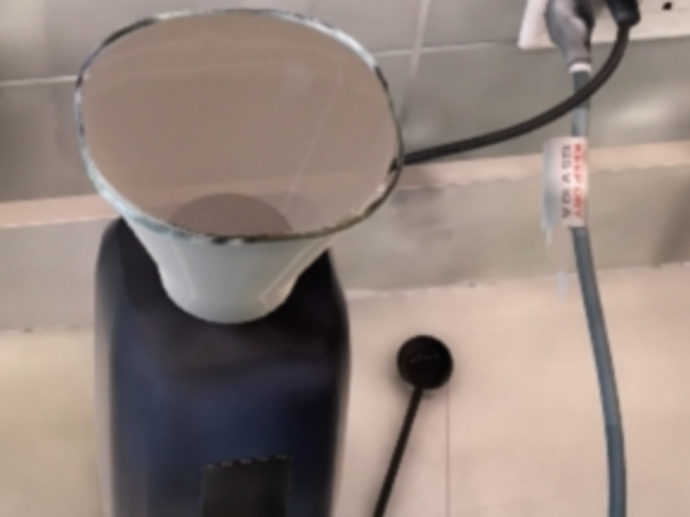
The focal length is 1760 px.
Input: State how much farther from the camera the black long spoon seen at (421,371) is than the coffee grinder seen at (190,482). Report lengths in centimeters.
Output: 25.3 cm
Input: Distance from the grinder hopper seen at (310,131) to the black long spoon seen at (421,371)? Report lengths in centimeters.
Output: 37.0 cm
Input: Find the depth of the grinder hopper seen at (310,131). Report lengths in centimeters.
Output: 77.7 cm
